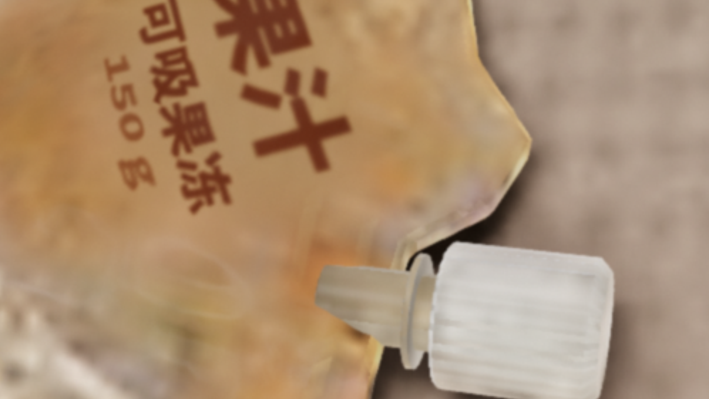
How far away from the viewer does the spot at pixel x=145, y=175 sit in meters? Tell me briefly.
Around 0.196 m.
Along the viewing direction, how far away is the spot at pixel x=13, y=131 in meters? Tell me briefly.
The depth is 0.205 m.
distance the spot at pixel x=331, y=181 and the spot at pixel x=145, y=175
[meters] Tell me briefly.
Around 0.024 m, point to point.
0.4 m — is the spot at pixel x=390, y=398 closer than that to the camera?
yes
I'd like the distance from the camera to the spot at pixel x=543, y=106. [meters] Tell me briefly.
Maybe 0.216 m.
